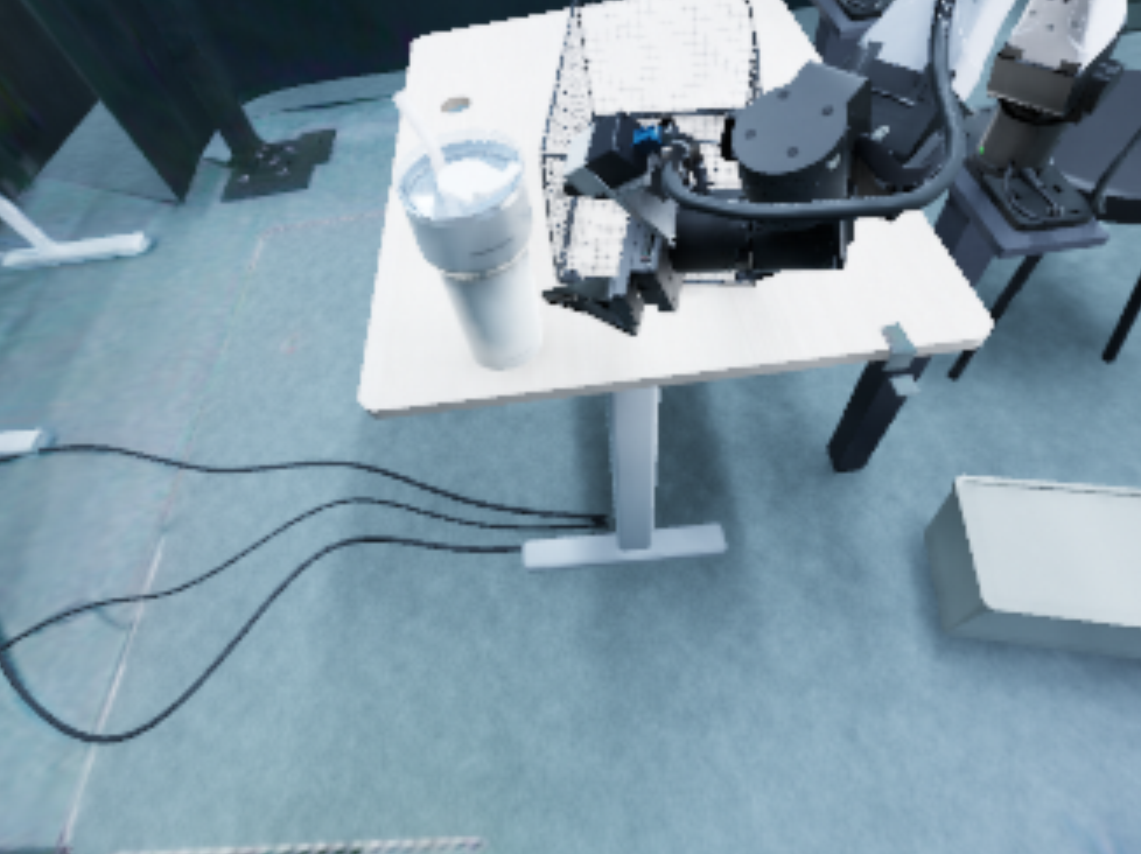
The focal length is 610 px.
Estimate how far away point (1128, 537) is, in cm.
83.9
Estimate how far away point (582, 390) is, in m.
0.591
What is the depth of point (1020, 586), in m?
0.824
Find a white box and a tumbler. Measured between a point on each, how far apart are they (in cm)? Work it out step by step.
White box: pixel (1100, 568), depth ≈ 82.2 cm
Tumbler: pixel (474, 246), depth ≈ 46.7 cm
Offset in the image plane ≈ 88.0 cm
Depth offset = 82.2 − 46.7 = 35.5 cm
Distance = √(offset in the image plane² + depth offset²) = √(88.0² + 35.5²) = 94.9 cm
